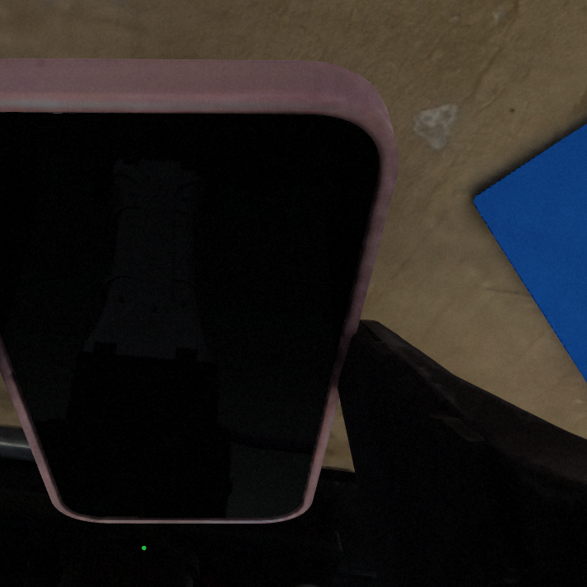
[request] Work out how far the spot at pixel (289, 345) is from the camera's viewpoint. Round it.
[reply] 6 inches
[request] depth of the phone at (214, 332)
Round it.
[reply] 5 inches
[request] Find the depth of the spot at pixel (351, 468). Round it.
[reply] 14 inches
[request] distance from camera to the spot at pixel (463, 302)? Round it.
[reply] 12 inches
